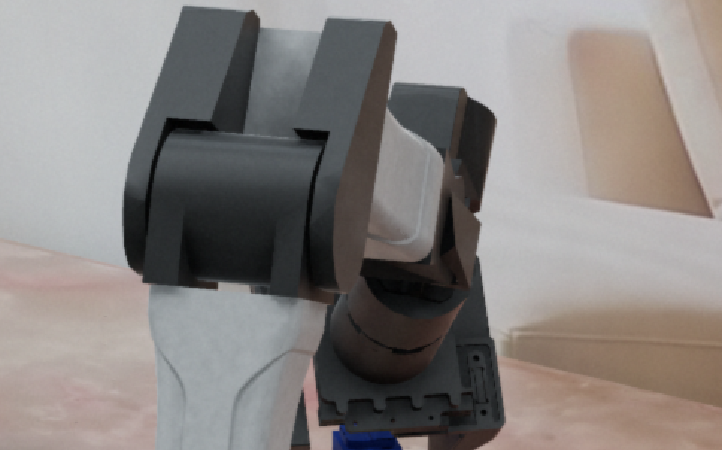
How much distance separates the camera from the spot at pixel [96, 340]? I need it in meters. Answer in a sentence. Along the camera's viewing axis, the spot at pixel [96, 340] is 2.48 meters out.
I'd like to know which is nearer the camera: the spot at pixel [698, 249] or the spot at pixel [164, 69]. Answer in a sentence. Measured from the camera, the closer of the spot at pixel [698, 249] and the spot at pixel [164, 69] is the spot at pixel [164, 69].
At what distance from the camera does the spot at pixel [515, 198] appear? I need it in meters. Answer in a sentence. The spot at pixel [515, 198] has a depth from the camera of 2.43 meters.
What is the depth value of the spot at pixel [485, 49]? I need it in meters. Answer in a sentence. Relative to the camera, the spot at pixel [485, 49] sits at a depth of 2.40 meters.
